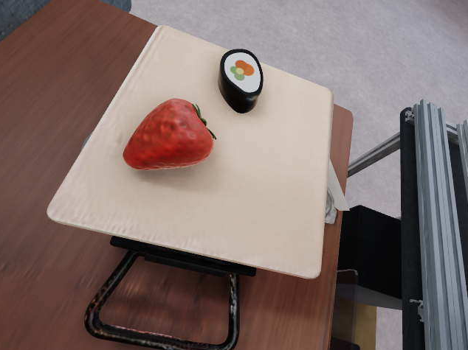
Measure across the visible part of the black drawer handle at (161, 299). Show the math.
Physical span ≈ 9.8 cm
Opposite edges: (101, 286), (239, 317)
Span in the image = sqrt((239 - 101)^2 + (317 - 286)^2) = 141 px
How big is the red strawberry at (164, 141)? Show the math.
Physical span ≈ 4.8 cm
Opposite edges: (126, 164), (204, 119)
Span in the image = sqrt((204 - 126)^2 + (164 - 119)^2) = 90 px
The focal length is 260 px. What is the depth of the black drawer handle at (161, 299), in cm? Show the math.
Distance = focal length * physical span / span in the image = 260 * 9.8 / 141 = 18.1 cm
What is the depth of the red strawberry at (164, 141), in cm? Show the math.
Distance = focal length * physical span / span in the image = 260 * 4.8 / 90 = 13.9 cm
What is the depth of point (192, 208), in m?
0.154
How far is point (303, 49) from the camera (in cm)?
146.6
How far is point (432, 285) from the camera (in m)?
0.281
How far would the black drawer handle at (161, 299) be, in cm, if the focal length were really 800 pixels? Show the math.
Distance = focal length * physical span / span in the image = 800 * 9.8 / 141 = 55.6 cm
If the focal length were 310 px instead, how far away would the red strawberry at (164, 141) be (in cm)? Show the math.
Distance = focal length * physical span / span in the image = 310 * 4.8 / 90 = 16.5 cm
